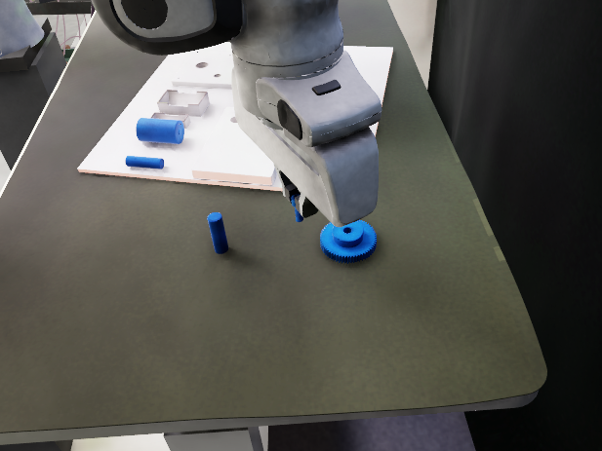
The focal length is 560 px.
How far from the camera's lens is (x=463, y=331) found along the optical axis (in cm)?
53.0

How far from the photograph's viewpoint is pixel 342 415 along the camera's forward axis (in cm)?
49.1

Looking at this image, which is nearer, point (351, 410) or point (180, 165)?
point (351, 410)

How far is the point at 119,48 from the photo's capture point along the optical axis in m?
1.02

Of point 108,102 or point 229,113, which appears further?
point 108,102

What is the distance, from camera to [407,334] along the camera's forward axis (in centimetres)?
53.1

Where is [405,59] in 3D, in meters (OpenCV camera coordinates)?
(0.170, -0.270, 0.922)

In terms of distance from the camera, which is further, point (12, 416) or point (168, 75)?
point (168, 75)

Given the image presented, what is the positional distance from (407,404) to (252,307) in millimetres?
178

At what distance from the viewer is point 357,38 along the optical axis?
0.99m

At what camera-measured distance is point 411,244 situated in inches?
24.25

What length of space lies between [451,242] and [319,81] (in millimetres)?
280

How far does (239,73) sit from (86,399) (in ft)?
1.04

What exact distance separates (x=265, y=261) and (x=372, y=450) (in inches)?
34.45

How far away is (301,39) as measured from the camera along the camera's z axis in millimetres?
400

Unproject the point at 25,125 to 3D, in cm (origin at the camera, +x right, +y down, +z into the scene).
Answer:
(-53.8, -19.7, 108.1)

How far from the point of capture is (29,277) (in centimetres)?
61.2
